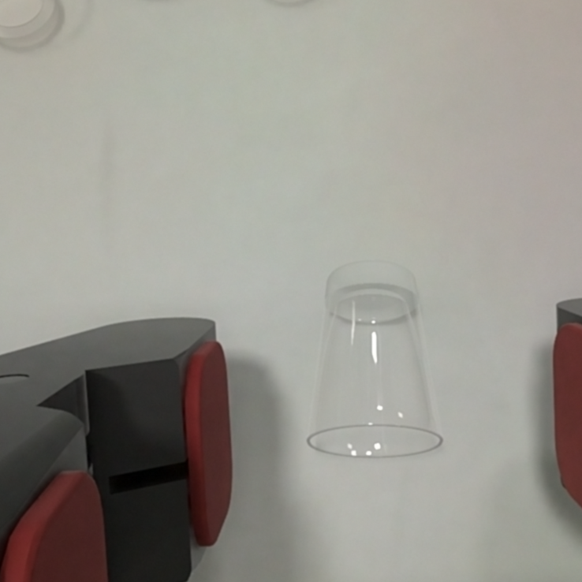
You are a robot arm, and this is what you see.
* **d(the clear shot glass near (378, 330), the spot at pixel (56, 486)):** 12.1 centimeters.
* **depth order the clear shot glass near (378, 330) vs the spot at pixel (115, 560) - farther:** The clear shot glass near (378, 330).
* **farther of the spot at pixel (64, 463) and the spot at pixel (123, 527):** The spot at pixel (123, 527).
